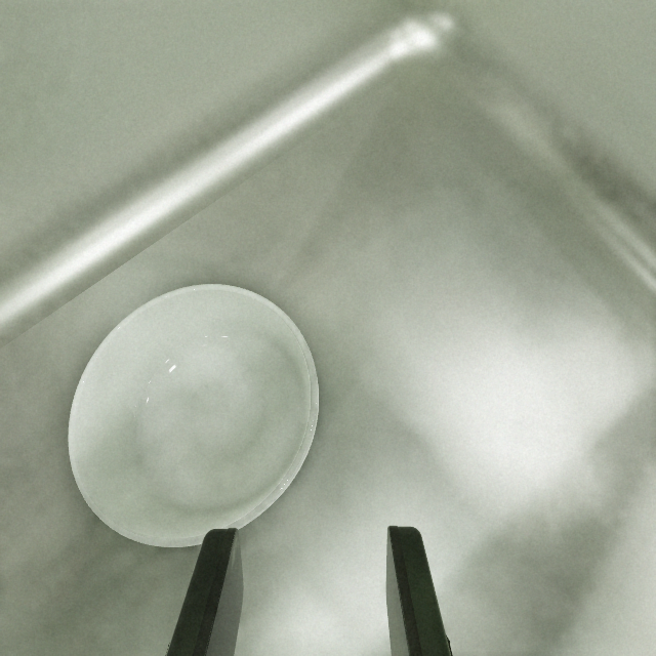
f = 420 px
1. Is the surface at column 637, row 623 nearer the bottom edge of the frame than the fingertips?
Yes.
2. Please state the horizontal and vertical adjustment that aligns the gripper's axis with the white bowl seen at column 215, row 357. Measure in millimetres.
Go 61 millimetres to the left and 26 millimetres down.
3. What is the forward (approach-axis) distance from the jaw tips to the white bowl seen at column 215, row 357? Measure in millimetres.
Close to 150 millimetres.
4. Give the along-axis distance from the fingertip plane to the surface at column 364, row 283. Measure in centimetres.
About 16.5 centimetres, forward only.
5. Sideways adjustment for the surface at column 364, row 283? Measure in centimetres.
2.4 centimetres to the right, more or less.
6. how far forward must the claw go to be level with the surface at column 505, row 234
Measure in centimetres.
18.2 centimetres in the pointing direction.
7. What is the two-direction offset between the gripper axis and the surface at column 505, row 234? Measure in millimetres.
Aligning the claw with the surface at column 505, row 234 in the gripper's frame takes 107 millimetres to the right and 38 millimetres up.
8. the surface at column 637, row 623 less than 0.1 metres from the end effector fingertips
no
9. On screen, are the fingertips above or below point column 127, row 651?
The fingertips appear above point column 127, row 651 in the image.
